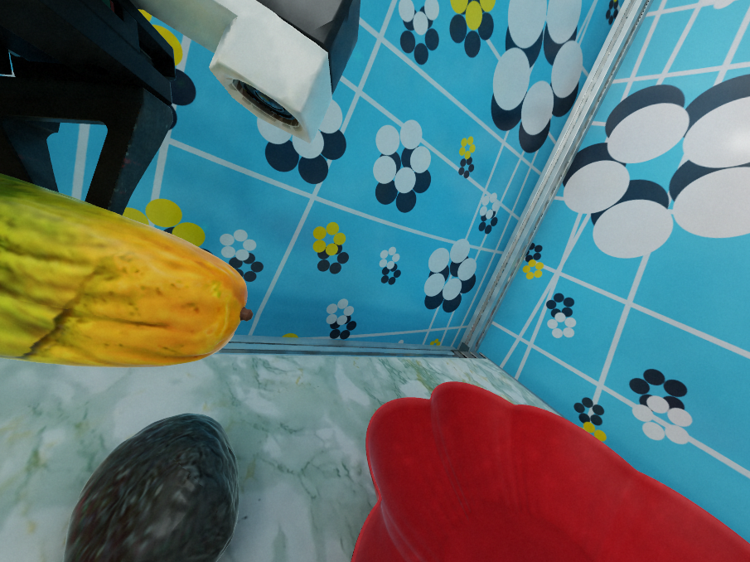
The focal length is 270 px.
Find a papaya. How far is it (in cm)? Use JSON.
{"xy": [46, 267], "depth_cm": 7.1}
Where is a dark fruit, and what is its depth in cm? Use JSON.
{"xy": [164, 489], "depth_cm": 10.5}
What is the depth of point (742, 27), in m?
0.363
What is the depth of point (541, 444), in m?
0.224
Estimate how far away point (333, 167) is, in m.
0.336
